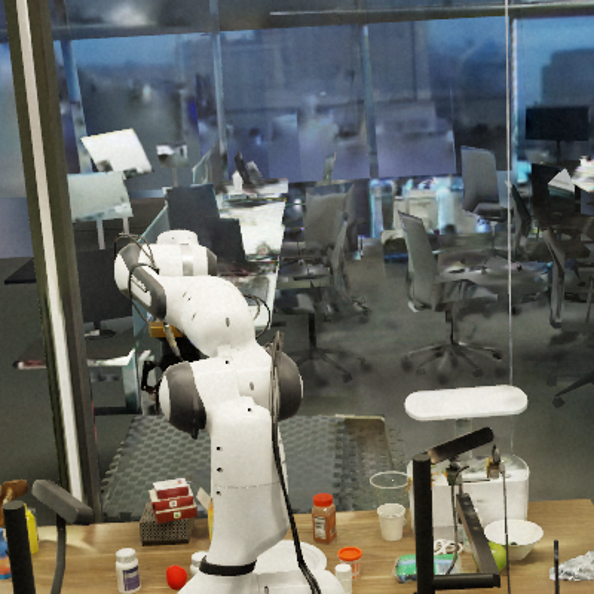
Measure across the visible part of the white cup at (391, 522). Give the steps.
Physical size ~ 8.3 cm
Endpoints: (391, 503), (391, 540)
Apparent size = 540 - 503 = 37 px
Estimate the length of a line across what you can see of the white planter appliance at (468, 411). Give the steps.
Physical size ~ 24.9 cm
Endpoints: (409, 416), (526, 407)
Apparent size = sqrt((526 - 409)**2 + (416 - 407)**2) = 117 px
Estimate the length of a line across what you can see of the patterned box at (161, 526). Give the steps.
Physical size ~ 11.9 cm
Endpoints: (139, 519), (189, 536)
Apparent size = sqrt((189 - 139)**2 + (536 - 519)**2) = 53 px
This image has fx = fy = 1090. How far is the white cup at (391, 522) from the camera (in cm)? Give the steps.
Depth = focal length * physical size / apparent size = 1090 * 8.3 / 37 = 244.5 cm
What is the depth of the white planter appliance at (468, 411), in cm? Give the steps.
Depth = focal length * physical size / apparent size = 1090 * 24.9 / 117 = 232.0 cm
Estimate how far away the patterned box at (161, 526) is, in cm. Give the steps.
Depth = focal length * physical size / apparent size = 1090 * 11.9 / 53 = 244.7 cm
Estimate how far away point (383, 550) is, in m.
2.375
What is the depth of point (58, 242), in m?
2.448
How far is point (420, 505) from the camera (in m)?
1.614
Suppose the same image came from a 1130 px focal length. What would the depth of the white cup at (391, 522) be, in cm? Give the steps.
Depth = focal length * physical size / apparent size = 1130 * 8.3 / 37 = 253.5 cm
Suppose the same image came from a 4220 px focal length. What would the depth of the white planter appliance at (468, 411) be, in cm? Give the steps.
Depth = focal length * physical size / apparent size = 4220 * 24.9 / 117 = 898.1 cm
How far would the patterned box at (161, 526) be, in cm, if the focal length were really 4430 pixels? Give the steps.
Depth = focal length * physical size / apparent size = 4430 * 11.9 / 53 = 994.7 cm
